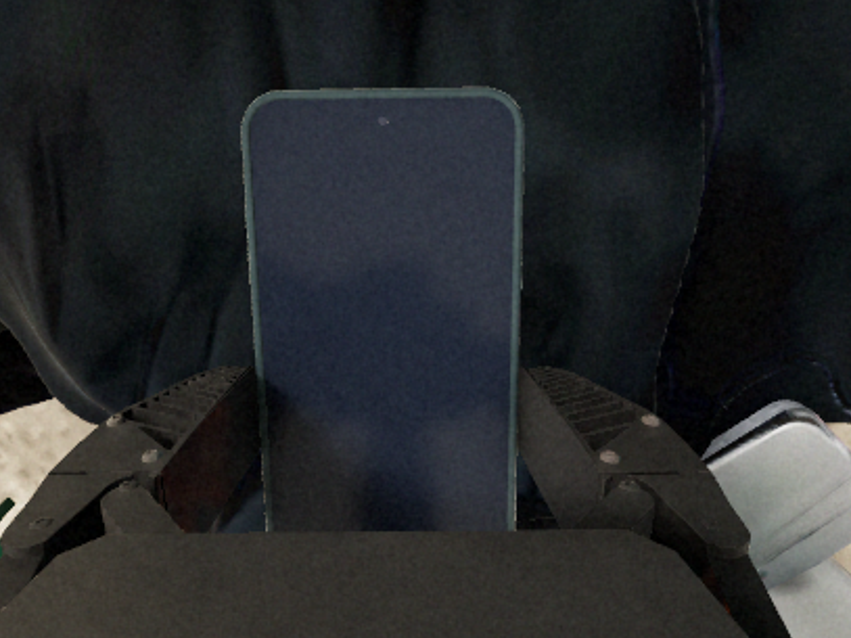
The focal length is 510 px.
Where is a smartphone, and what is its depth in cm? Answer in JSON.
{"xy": [346, 335], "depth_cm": 15.0}
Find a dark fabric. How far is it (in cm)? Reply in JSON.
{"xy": [19, 392], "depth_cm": 59.0}
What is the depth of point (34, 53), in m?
0.22
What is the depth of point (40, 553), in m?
0.08
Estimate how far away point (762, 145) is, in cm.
21.0
